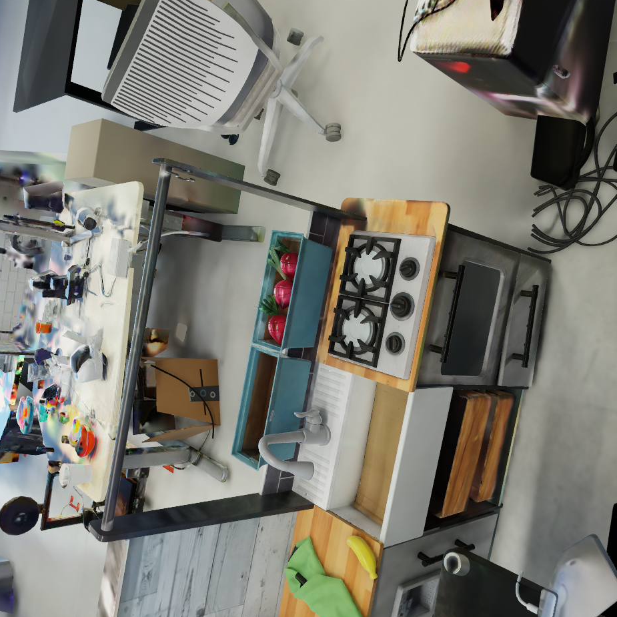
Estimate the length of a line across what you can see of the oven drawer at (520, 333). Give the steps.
Actual span ≈ 33.2 cm
Endpoints: (513, 386), (531, 256)
Span in the image = √((531 − 513)² + (386 − 256)²) = 131 px
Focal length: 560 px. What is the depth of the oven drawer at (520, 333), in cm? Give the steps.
Depth = focal length × actual span / span in the image = 560 × 33.2 / 131 = 141.9 cm
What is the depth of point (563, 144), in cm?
146.7
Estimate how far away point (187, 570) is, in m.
1.175
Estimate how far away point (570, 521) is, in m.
1.430
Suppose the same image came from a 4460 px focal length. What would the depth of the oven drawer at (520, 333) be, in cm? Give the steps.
Depth = focal length × actual span / span in the image = 4460 × 33.2 / 131 = 1130.3 cm
